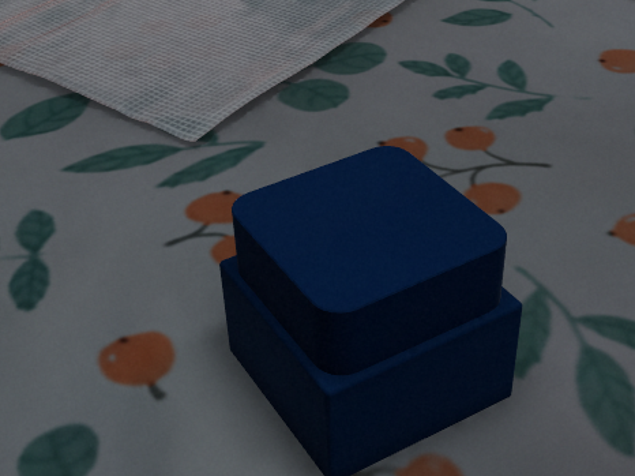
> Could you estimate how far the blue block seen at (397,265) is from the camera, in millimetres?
The distance between the lens and the blue block seen at (397,265) is 246 mm.
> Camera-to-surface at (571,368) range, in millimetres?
Seen from the camera, the surface at (571,368) lies at a depth of 296 mm.
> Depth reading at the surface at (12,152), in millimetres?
Measured from the camera, the surface at (12,152) is 407 mm away.
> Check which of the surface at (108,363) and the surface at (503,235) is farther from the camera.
Between the surface at (108,363) and the surface at (503,235), the one lying at greater depth is the surface at (108,363).
